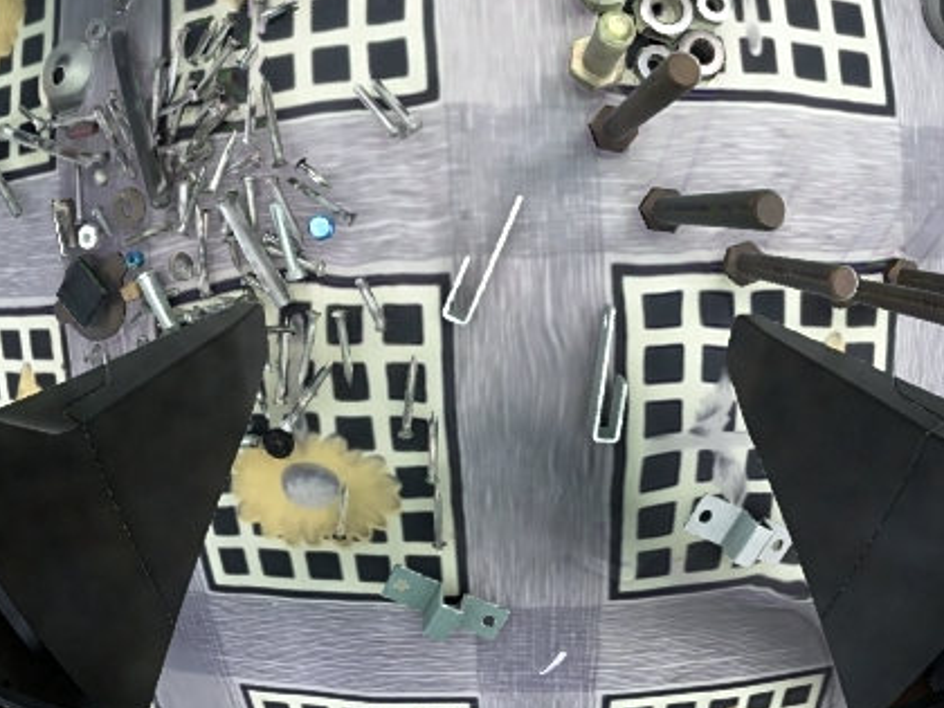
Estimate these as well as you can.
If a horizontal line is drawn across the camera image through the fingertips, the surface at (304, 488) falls below it.
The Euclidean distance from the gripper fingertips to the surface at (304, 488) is 14.3 cm.
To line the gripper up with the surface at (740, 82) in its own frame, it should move 8.9 cm to the right and 3.9 cm up.
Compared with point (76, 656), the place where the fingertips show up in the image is higher.
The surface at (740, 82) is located 14.4 cm from the end effector's fingertips.
